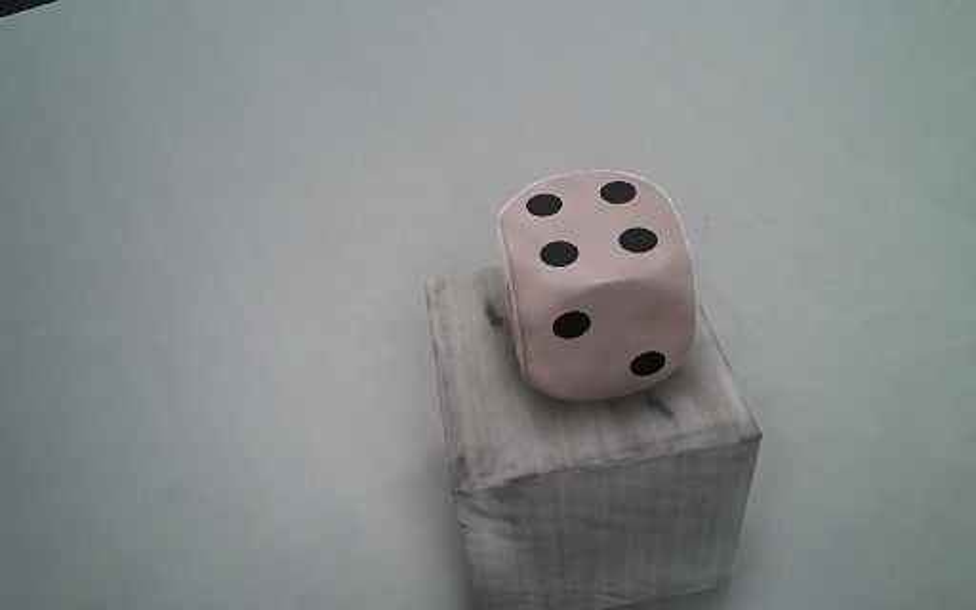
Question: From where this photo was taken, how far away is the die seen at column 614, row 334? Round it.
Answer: 12 centimeters

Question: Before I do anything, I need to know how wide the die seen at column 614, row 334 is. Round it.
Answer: 3 centimeters

